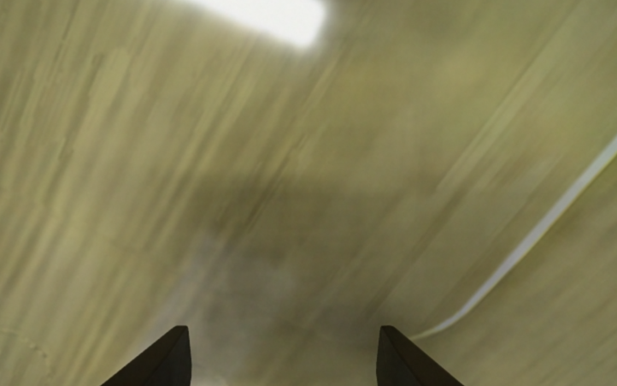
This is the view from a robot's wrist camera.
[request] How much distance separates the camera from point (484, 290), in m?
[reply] Roughly 0.137 m from the viewpoint.
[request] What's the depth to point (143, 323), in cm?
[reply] 13.9 cm.
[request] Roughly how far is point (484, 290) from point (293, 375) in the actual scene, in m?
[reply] 0.064 m
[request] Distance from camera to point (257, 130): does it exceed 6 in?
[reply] Nope
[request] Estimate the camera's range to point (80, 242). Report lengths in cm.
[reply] That's 12.7 cm.
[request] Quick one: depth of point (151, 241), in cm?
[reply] I'd estimate 12.8 cm.
